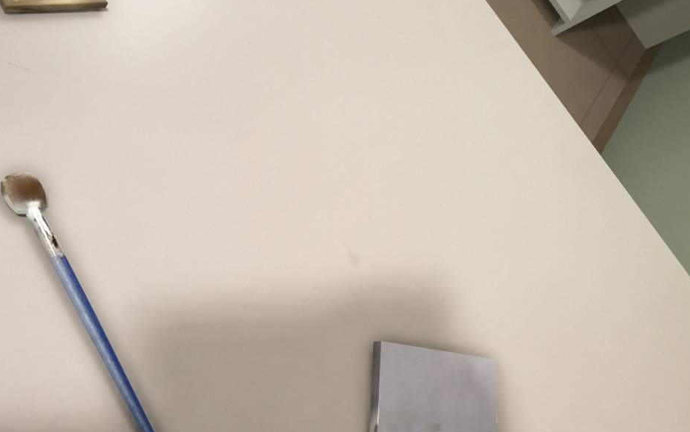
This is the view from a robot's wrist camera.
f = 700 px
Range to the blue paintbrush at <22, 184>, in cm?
33.4cm.
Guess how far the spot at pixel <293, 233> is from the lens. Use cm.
42.1cm.
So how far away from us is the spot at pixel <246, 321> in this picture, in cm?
39.2cm.
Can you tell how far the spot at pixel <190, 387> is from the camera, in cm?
36.7cm.
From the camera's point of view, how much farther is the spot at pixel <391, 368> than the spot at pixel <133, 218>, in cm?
6.0cm.
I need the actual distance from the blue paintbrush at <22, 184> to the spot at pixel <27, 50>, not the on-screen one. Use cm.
7.3cm.
